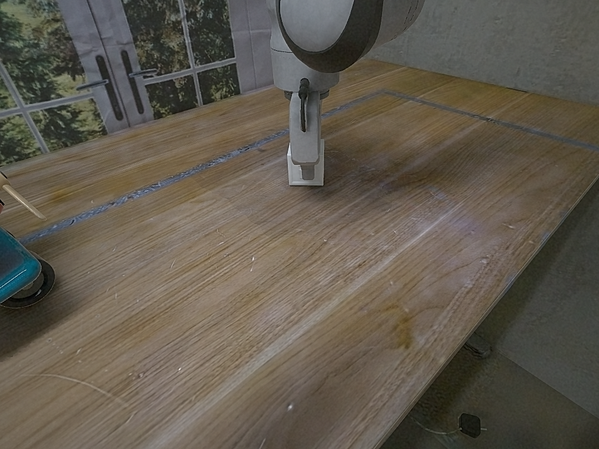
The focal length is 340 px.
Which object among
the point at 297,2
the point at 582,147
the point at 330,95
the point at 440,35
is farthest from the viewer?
the point at 440,35

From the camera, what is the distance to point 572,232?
88.3 centimetres

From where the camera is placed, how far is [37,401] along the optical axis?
291 millimetres

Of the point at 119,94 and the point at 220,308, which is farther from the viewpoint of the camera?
the point at 119,94

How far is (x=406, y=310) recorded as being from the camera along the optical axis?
1.150 feet

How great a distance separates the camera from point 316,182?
0.528 meters

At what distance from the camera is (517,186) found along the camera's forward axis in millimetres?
515

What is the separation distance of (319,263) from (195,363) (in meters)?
0.173

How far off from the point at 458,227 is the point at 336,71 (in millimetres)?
263

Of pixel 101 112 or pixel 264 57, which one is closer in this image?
pixel 101 112

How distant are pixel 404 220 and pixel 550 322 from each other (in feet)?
2.944

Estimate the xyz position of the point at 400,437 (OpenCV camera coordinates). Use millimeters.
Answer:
(308, 644, 1031)

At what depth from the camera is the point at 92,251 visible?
0.436 m

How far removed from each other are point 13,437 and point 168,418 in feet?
0.399

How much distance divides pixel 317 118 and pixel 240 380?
28.7 centimetres

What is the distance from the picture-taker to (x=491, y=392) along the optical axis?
112.2 cm

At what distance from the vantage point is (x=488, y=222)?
1.488 feet

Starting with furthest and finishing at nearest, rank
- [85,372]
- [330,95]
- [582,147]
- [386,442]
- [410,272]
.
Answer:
[386,442] → [330,95] → [582,147] → [410,272] → [85,372]

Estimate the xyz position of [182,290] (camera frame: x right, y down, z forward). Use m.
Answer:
(-0.131, 0.074, 0.381)

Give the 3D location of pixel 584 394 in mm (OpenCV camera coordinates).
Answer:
(882, 525, 1052)

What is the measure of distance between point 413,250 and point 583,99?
66.9 centimetres

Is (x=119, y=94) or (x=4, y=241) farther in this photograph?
(x=119, y=94)

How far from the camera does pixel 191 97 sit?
80.5 cm
